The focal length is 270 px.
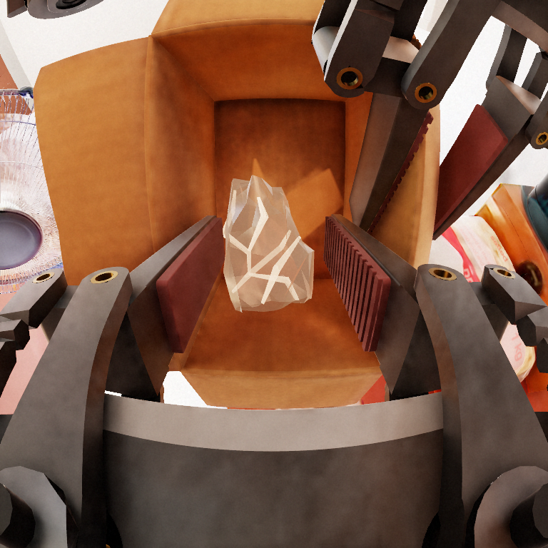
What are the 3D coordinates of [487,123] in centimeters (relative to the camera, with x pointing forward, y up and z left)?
(6.3, 5.4, -7.6)

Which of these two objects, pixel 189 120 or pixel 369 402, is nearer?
pixel 189 120

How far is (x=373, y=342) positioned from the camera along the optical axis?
0.064m

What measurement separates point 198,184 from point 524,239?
1.207ft

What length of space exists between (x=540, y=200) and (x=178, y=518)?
0.407m

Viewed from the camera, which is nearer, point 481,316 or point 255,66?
point 481,316

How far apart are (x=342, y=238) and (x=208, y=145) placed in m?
0.102

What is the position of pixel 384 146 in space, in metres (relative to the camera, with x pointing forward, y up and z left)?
(0.072, 0.040, -0.034)

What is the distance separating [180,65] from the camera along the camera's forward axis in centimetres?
8.2

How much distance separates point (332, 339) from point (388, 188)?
7.2cm

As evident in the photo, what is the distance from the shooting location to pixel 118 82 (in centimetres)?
5.9

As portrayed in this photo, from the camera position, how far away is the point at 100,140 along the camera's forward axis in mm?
65

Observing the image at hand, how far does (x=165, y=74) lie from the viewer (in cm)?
7.1

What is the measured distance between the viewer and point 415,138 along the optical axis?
67 millimetres

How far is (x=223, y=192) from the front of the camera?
0.166 meters

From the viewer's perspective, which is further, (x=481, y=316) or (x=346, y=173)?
(x=346, y=173)

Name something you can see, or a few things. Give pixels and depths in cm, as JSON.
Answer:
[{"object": "clear plastic wrapper", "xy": [258, 223], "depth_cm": 14.8}]

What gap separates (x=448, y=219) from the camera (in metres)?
0.104
